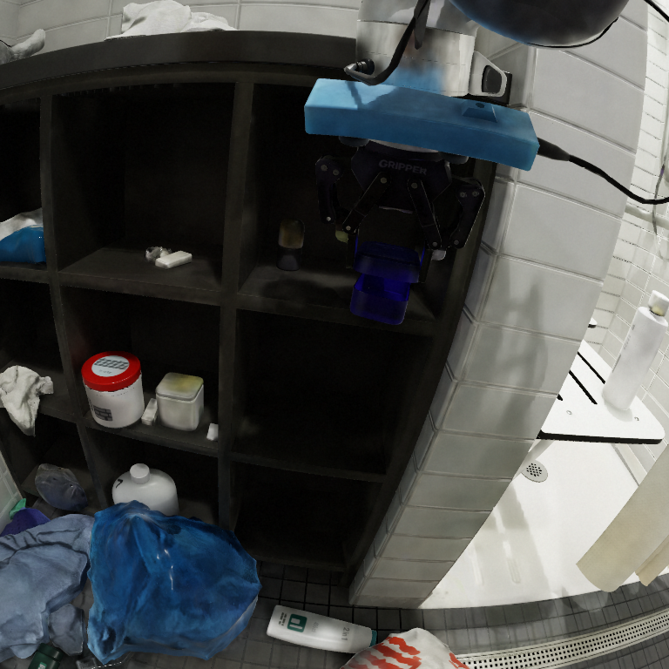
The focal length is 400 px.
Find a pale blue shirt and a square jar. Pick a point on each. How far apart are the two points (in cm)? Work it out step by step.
Pale blue shirt: at (56, 561), depth ≈ 59.3 cm
Square jar: at (186, 405), depth ≈ 56.8 cm
Offset in the image plane ≈ 44.3 cm
Depth offset = 59.3 - 56.8 = 2.5 cm
Distance = √(offset in the image plane² + depth offset²) = √(44.3² + 2.5²) = 44.4 cm
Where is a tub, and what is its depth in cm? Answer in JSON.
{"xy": [120, 407], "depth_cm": 56.1}
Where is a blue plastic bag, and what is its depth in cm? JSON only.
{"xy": [167, 604], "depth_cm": 46.1}
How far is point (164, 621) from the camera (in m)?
0.461
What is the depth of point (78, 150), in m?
0.455
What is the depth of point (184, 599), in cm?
47.2
